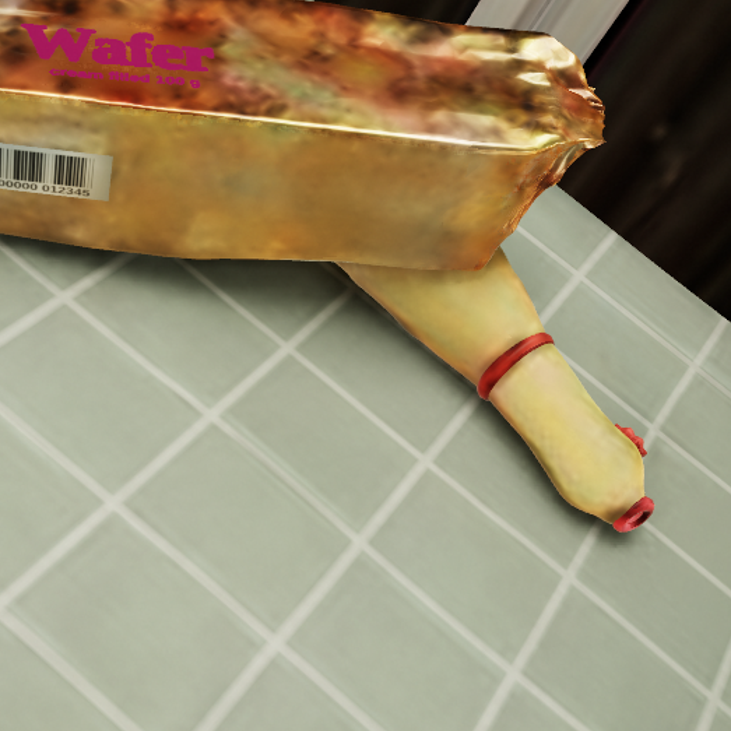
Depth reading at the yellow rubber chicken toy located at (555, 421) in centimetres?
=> 32.4
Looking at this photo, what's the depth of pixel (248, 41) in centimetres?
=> 30.0
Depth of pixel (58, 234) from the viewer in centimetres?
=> 29.9
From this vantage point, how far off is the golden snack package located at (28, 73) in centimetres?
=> 27.4
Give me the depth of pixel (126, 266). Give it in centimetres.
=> 31.6
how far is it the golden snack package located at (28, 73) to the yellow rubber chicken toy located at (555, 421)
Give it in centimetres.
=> 15.8
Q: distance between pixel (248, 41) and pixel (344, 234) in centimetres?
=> 5.3
